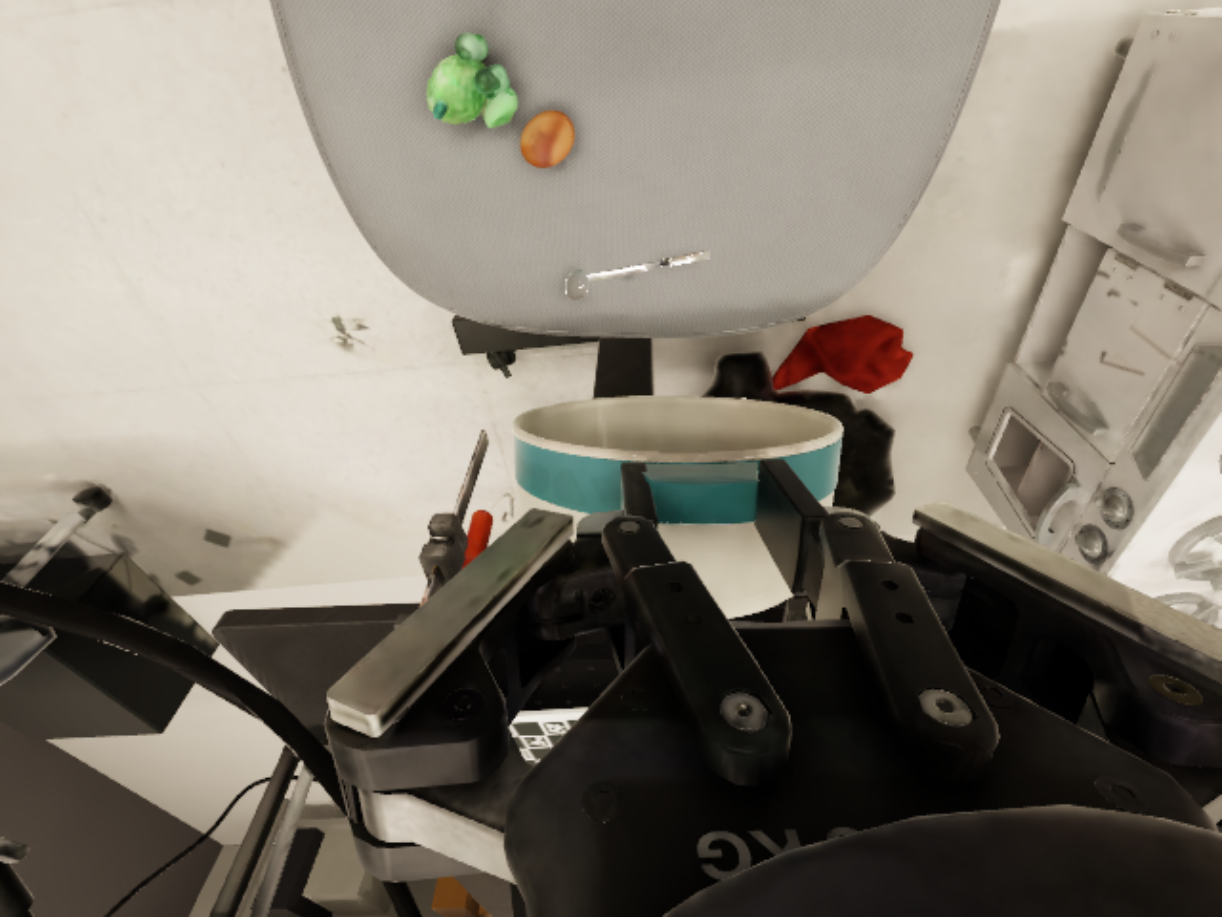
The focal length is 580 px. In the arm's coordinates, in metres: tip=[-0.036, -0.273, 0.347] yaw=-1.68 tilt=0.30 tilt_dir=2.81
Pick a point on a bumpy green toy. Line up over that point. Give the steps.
Bumpy green toy: at (472, 83)
Where the gripper would land: (664, 182)
Offset right in the image ~ -0.133 m
Offset up in the image ~ 0.064 m
Image right, in the arm's axes = (cos(yaw), sin(yaw)) = (cos(-1.68), sin(-1.68)) = (-0.109, -0.994)
Image up, in the arm's axes = (-sin(yaw), cos(yaw)) = (0.994, -0.109)
Move = offset right * image right + offset up * image up = -0.133 * (-0.109, -0.994) + 0.064 * (0.994, -0.109) = (0.078, 0.125) m
Target = tip + move = (-0.036, -0.273) + (0.078, 0.125) = (0.042, -0.148) m
Distance to move = sqrt(0.078**2 + 0.125**2) = 0.147 m
Lined up already (within 0.02 m)? 0.147 >= 0.02, so no
